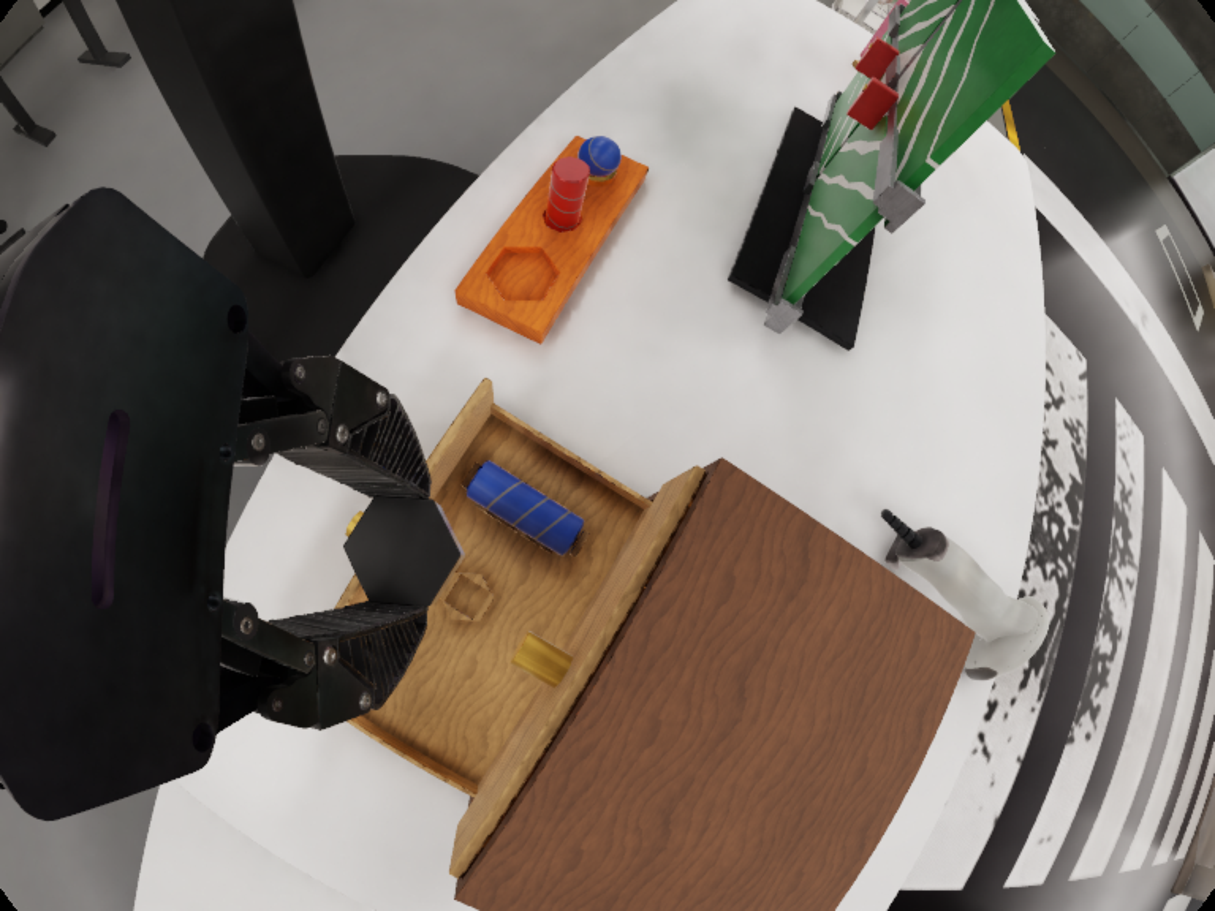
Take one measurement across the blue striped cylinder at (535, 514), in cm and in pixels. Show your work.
Actual span ≈ 6.3 cm
Endpoints: (474, 476), (574, 539)
Apparent span = sqrt((574 - 474)^2 + (539 - 476)^2) = 118 px
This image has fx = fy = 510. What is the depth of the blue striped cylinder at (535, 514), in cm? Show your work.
Depth = focal length * actual span / apparent span = 510 * 6.3 / 118 = 27.2 cm
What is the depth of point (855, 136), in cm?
30.7
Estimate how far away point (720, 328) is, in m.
0.360
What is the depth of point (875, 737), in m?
0.190
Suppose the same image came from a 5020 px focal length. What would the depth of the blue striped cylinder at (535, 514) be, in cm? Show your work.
Depth = focal length * actual span / apparent span = 5020 * 6.3 / 118 = 268.0 cm
